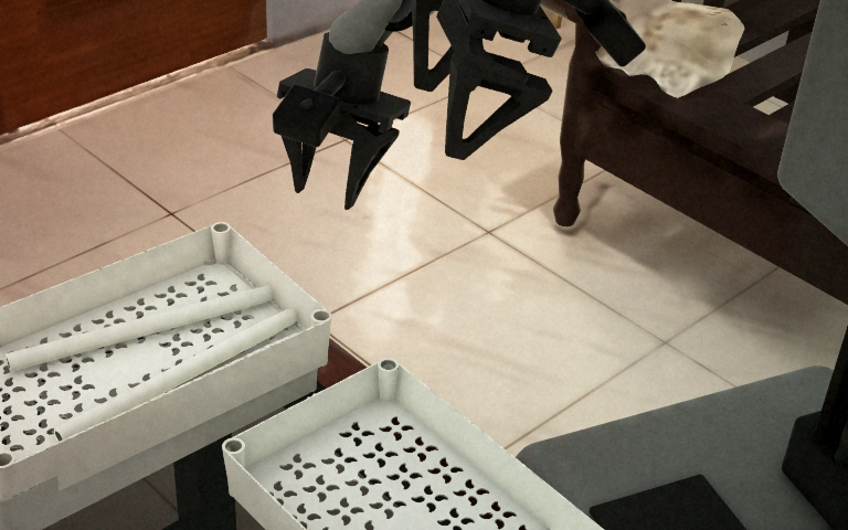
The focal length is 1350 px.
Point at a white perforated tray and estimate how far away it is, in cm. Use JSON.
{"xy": [258, 452], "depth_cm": 116.4}
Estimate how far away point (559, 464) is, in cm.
155.0
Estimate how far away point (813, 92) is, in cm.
118.4
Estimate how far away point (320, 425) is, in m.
1.204
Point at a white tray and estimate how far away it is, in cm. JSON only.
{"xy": [49, 505], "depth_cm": 110.5}
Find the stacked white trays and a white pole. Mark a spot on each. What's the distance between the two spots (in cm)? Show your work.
Stacked white trays: at (32, 313), depth ≈ 122.7 cm
White pole: at (144, 322), depth ≈ 123.4 cm
Offset in the image plane ≈ 10.1 cm
Depth offset = 123.4 − 122.7 = 0.7 cm
Distance = √(offset in the image plane² + depth offset²) = √(10.1² + 0.7²) = 10.1 cm
